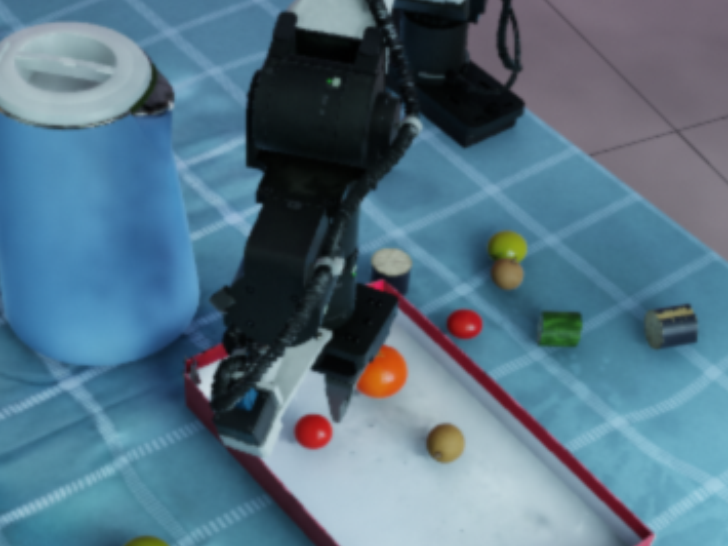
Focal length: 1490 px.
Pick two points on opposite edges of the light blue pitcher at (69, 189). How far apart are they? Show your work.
Real size ≈ 25.4 cm
Edge pixels: (19, 30), (124, 362)
Apparent size = sqrt((124 - 19)^2 + (362 - 30)^2) = 348 px
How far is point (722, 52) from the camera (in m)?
2.589
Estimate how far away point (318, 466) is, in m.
1.076
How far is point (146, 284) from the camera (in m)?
1.095
